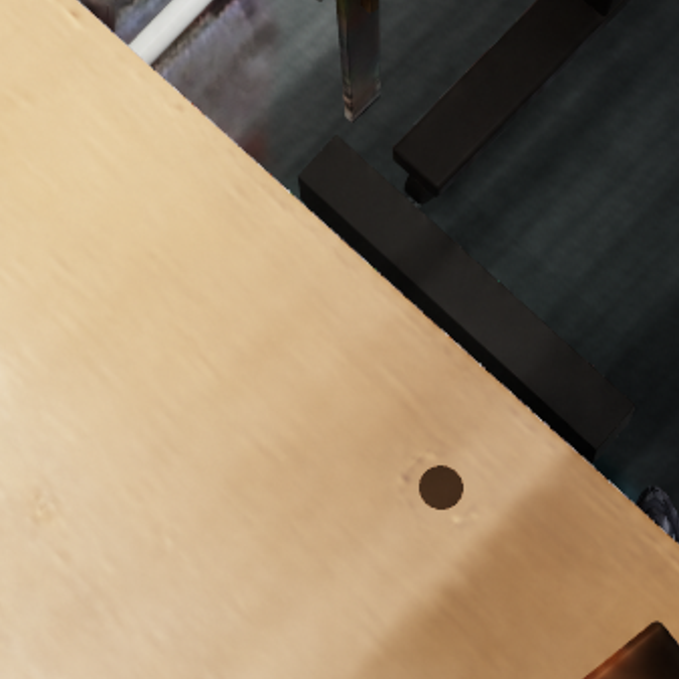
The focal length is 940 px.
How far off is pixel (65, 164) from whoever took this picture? about 8.2 in
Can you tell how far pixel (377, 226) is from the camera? about 39.6 in
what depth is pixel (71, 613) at about 7.3 in
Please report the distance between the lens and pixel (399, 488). about 7.3 in
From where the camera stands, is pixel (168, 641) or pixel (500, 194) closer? pixel (168, 641)
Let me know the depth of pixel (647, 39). about 45.0 in
